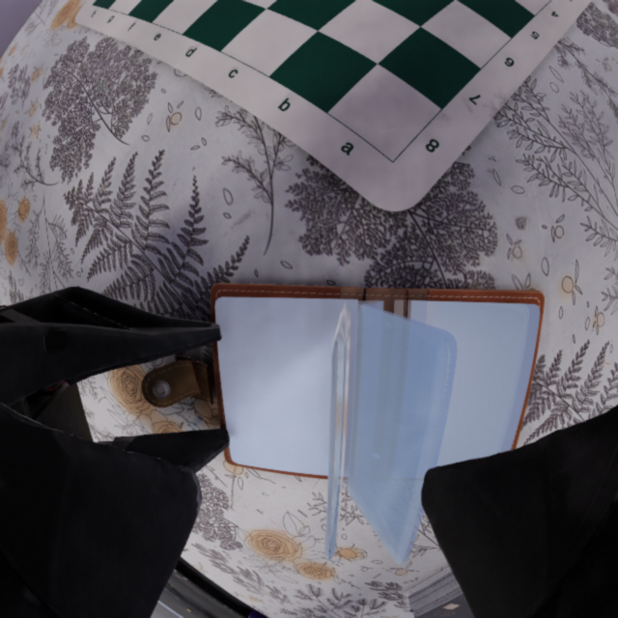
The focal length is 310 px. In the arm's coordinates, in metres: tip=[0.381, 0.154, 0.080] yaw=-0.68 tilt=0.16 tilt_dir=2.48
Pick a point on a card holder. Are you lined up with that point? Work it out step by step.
Card holder: at (408, 364)
Going straight down, the gripper lands at: (333, 379)
Gap right in the picture ≈ 0.026 m
Gap up in the picture ≈ 0.025 m
Picture right, in the arm's axes = (cos(yaw), sin(yaw)) = (cos(-0.68), sin(-0.68)) = (0.778, -0.629)
Picture up, in the arm's axes = (-sin(yaw), cos(yaw)) = (0.629, 0.778)
Move = gap right · picture right + gap up · picture up = 0.026 · (0.778, -0.629) + 0.025 · (0.629, 0.778) = (0.036, 0.003) m
Goal = tip + move = (0.381, 0.154) + (0.036, 0.003) = (0.417, 0.157) m
Distance to move = √(0.036² + 0.003²) = 0.036 m
Lined up (within 0.02 m)? 0.036 ≥ 0.02, so no
